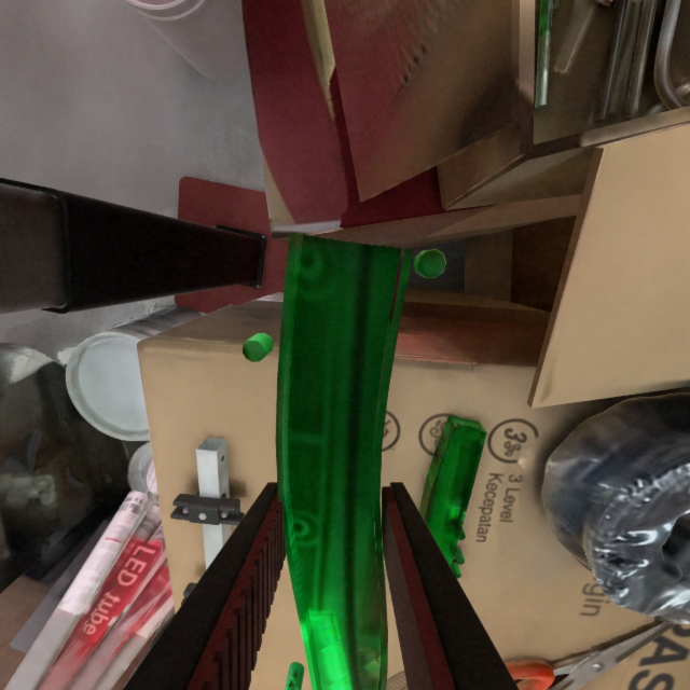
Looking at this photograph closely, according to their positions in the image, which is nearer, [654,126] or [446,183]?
[654,126]

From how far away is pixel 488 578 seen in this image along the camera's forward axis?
24.9 cm

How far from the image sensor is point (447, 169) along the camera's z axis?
0.181m

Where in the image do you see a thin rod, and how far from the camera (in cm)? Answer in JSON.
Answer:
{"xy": [615, 54], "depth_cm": 18.3}

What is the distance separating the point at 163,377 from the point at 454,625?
228 mm

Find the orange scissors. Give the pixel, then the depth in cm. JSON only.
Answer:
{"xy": [518, 670], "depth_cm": 26.3}

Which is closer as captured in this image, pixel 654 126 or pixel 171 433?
pixel 654 126

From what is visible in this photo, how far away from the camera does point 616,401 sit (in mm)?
203

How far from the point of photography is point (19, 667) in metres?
0.540

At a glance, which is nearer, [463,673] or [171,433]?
[463,673]

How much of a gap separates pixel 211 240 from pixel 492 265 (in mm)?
755

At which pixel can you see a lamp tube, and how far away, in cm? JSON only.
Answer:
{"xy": [106, 547], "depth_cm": 68.4}

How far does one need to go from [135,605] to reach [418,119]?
1004mm

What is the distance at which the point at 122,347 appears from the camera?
88.7 centimetres

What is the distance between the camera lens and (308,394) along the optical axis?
0.288 feet

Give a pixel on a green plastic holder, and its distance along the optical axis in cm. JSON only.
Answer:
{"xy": [453, 466], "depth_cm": 21.1}

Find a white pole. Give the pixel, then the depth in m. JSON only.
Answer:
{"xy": [216, 501], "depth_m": 0.220}

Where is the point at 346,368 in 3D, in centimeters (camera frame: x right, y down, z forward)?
(0.0, 0.7, 8.5)

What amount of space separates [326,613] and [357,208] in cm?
23.4

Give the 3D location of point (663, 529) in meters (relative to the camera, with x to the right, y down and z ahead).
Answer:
(0.172, 0.100, 0.161)

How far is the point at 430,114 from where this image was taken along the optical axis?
11.1 centimetres

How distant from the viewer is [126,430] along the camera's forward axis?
0.963m
